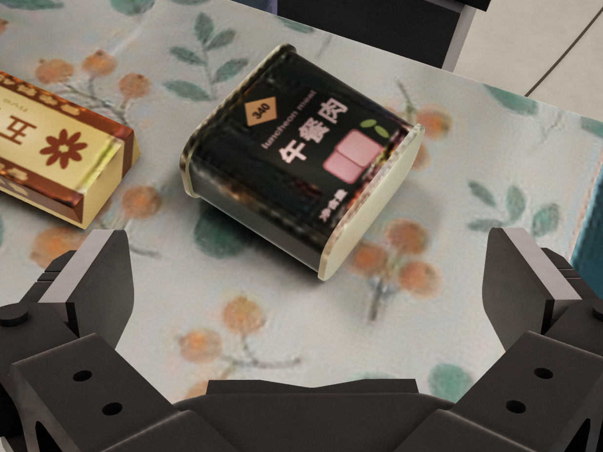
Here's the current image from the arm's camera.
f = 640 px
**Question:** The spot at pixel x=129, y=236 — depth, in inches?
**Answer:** Approx. 13.7 inches.

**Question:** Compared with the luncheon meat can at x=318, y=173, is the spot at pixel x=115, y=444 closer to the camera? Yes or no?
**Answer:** Yes.

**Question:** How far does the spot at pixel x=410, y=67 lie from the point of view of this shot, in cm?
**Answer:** Approx. 41.2 centimeters.

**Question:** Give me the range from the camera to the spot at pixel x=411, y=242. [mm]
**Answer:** Approx. 355 millimeters.

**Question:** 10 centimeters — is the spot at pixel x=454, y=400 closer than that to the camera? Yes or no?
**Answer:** No.

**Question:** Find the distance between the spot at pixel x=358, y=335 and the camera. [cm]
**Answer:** Approx. 32.9 centimeters.

